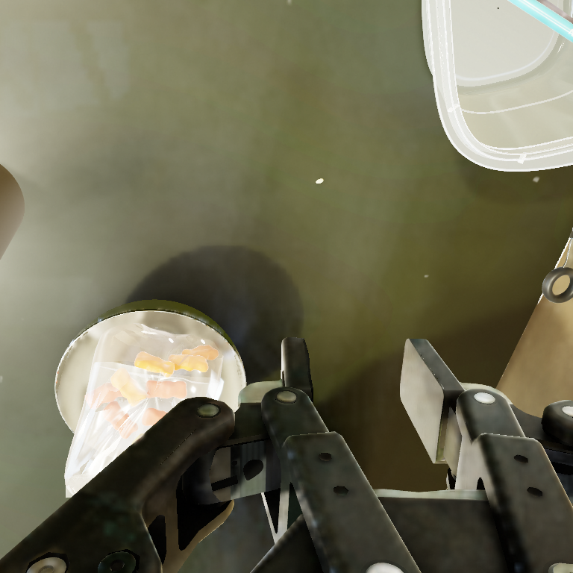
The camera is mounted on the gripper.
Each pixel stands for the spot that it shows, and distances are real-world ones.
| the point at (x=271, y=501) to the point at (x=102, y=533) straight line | 4.9 cm |
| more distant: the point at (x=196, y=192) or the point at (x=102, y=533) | The point at (x=196, y=192) |
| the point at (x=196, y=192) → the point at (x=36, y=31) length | 12.7 cm |
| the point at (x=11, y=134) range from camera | 31.6 cm |
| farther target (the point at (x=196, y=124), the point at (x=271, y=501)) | The point at (x=196, y=124) |
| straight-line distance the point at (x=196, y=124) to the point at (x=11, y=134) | 11.2 cm |
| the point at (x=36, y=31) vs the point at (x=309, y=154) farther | The point at (x=309, y=154) |
